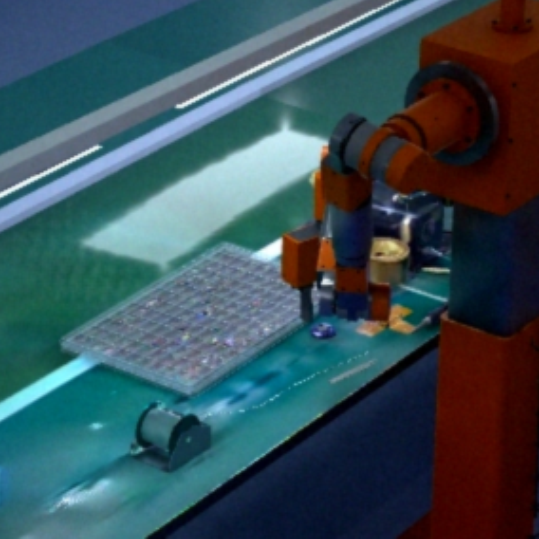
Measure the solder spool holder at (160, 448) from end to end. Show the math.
Actual span ≈ 11.5 cm
Edges: (137, 426), (202, 452)
Apparent span = √((202 − 137)² + (452 − 426)²) = 70 px
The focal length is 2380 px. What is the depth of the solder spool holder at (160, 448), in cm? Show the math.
Distance = focal length × actual span ÷ apparent span = 2380 × 11.5 ÷ 70 = 391.0 cm
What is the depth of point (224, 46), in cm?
543.2
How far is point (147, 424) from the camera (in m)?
3.801
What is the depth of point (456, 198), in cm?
378.5
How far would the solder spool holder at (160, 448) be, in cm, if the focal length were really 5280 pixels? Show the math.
Distance = focal length × actual span ÷ apparent span = 5280 × 11.5 ÷ 70 = 867.4 cm
